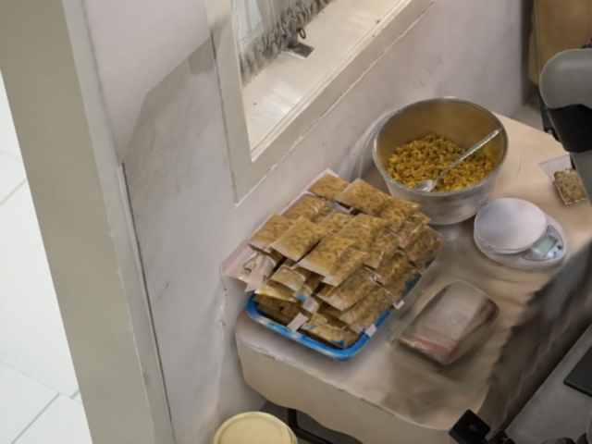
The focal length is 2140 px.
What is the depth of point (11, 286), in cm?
373.7
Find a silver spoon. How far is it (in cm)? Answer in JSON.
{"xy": [430, 186], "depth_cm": 333.7}
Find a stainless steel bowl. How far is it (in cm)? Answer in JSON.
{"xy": [454, 205], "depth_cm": 327.8}
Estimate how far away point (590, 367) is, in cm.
318.5
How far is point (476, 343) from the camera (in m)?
3.175
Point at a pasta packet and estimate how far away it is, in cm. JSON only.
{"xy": [366, 196], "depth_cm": 322.4}
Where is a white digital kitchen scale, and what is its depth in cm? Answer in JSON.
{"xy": [523, 227], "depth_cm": 329.0}
